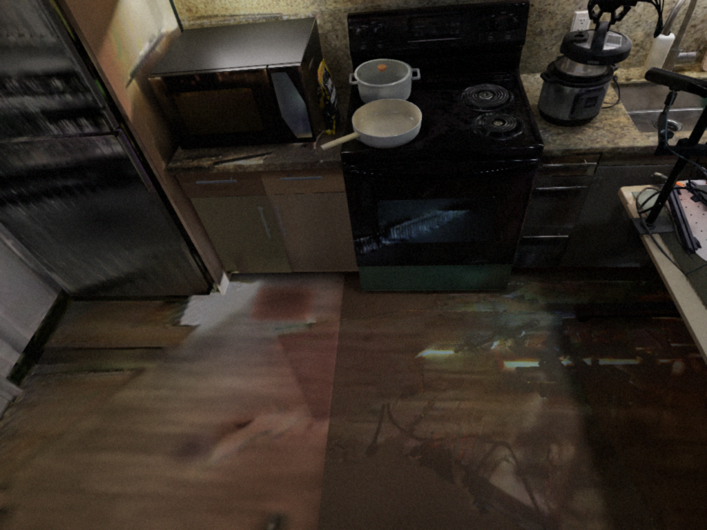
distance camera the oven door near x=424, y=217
about 1.9 m
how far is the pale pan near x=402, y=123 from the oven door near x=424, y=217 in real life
about 0.4 m
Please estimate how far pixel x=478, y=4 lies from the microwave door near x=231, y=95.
about 1.1 m
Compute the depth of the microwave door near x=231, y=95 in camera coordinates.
about 1.7 m
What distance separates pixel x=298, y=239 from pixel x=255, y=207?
about 0.3 m
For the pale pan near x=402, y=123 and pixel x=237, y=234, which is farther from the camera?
pixel x=237, y=234
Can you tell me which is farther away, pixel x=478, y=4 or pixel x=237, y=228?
pixel x=237, y=228
